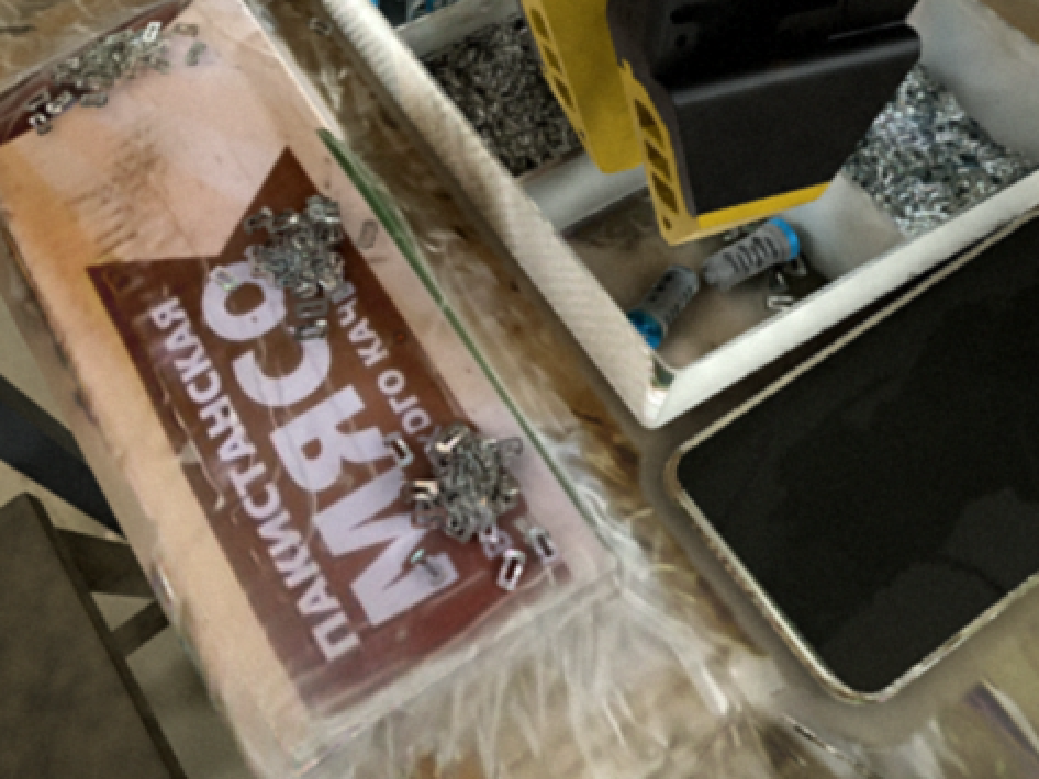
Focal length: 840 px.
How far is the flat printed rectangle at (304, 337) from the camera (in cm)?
30.1
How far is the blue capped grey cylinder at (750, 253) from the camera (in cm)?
28.3
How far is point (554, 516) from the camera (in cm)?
26.3
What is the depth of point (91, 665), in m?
0.603
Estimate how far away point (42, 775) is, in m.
0.576
